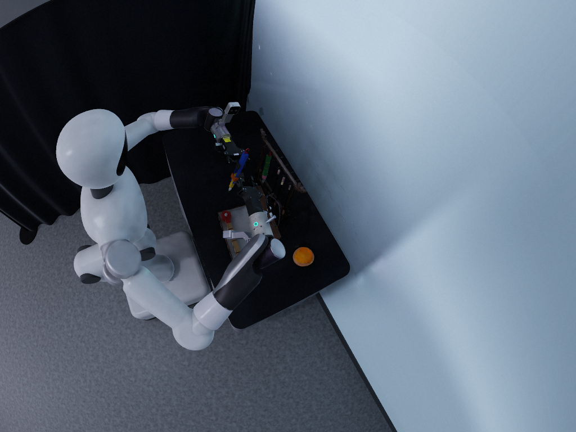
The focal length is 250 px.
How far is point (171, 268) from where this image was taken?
139.7 cm

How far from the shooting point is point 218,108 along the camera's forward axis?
931mm

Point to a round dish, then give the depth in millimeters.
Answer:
[305,258], 1198 millimeters

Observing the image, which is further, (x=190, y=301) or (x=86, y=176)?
(x=190, y=301)

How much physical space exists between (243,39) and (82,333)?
236.3cm

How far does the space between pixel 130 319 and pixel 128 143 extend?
137.0 centimetres

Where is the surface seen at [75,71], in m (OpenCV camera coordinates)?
(-1.146, -0.780, 0.838)

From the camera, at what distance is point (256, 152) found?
4.673 ft

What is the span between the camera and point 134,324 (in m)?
1.486

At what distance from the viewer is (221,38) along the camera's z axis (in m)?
1.155

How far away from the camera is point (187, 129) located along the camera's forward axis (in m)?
1.407

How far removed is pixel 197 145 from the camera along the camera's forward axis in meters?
1.368

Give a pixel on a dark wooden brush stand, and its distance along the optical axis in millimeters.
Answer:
(257,173), 1251 millimeters

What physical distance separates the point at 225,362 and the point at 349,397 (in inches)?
38.81

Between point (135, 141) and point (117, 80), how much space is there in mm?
611

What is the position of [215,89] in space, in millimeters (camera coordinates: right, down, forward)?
(-484, -839, 1473)

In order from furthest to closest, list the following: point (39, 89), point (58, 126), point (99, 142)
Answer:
point (58, 126) → point (39, 89) → point (99, 142)

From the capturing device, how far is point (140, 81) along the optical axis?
1.149 m

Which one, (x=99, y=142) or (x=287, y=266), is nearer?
(x=99, y=142)
